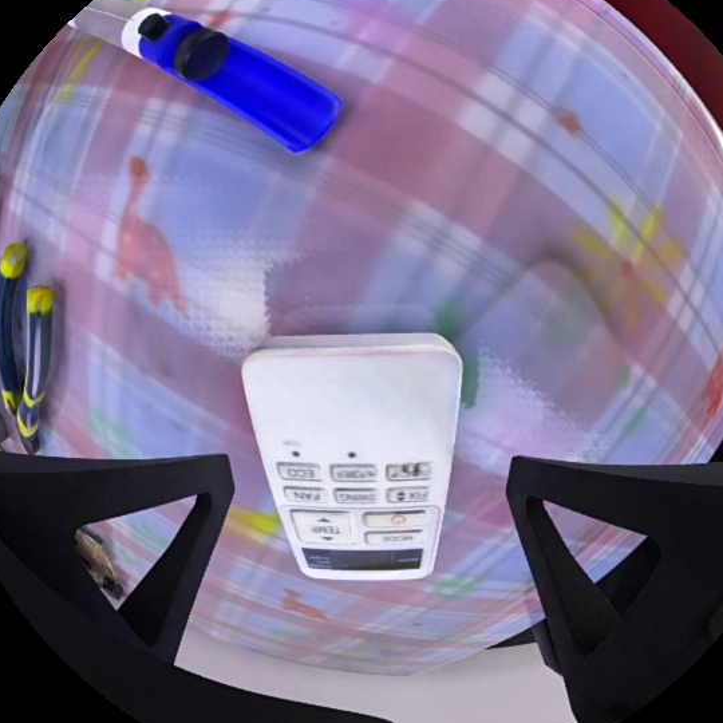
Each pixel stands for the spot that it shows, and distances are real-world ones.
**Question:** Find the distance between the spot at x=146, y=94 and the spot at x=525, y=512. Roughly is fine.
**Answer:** Around 7 inches.

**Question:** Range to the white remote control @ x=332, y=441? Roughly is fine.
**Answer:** Around 3 inches.

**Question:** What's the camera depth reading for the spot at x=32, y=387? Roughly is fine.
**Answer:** Around 4 inches.

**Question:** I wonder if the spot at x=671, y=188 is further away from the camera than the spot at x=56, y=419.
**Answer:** No.

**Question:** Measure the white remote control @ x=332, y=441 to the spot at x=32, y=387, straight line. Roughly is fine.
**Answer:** Around 6 inches.

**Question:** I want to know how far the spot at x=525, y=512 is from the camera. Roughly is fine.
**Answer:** Around 3 inches.

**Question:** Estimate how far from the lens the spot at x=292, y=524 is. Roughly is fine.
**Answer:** Around 4 inches.

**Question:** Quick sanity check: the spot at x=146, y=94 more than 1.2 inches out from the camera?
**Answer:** Yes.

